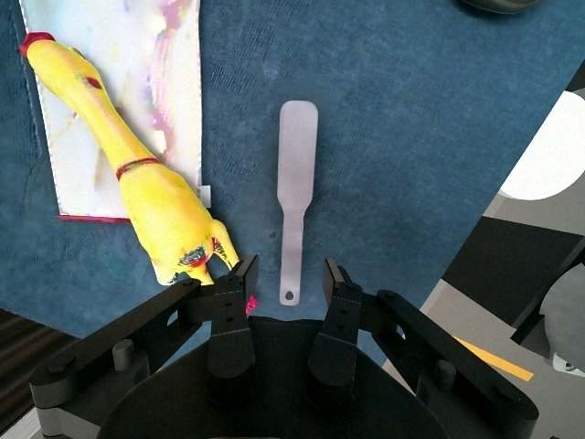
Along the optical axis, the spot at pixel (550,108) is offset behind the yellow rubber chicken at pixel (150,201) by 3 centimetres.
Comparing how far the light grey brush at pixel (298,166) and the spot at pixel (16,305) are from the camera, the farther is the spot at pixel (16,305).
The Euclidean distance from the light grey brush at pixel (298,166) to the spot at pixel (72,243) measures 30 centimetres.
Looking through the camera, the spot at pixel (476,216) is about 24 centimetres away.
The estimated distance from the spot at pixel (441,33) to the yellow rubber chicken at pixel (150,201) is 33 centimetres.
